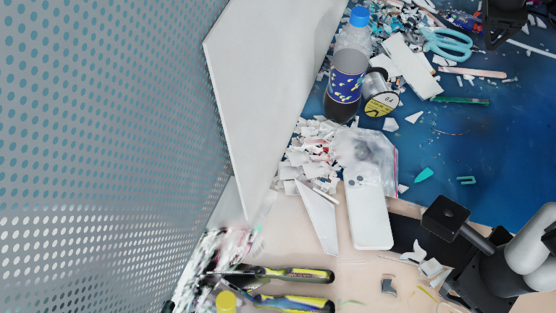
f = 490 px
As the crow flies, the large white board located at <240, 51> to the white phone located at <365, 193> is 32.6cm.
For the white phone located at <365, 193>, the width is 6.4cm.
